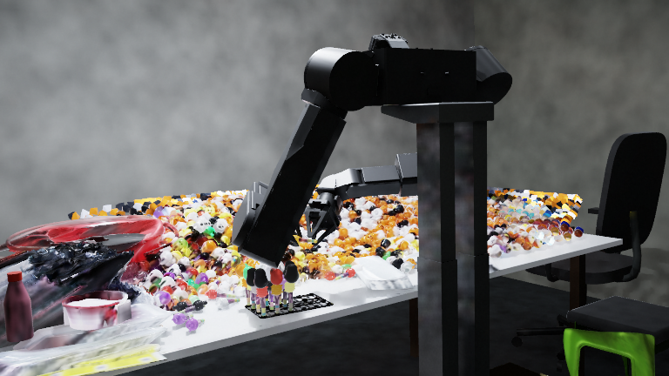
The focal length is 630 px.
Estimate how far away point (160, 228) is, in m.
1.876
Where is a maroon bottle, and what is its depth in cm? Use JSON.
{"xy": [17, 323], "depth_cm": 131.4}
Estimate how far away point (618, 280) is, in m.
2.984
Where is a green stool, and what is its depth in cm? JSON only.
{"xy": [632, 330], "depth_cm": 181.2}
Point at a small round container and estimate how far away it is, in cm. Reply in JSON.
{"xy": [81, 318], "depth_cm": 134.3}
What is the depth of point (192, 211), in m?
2.065
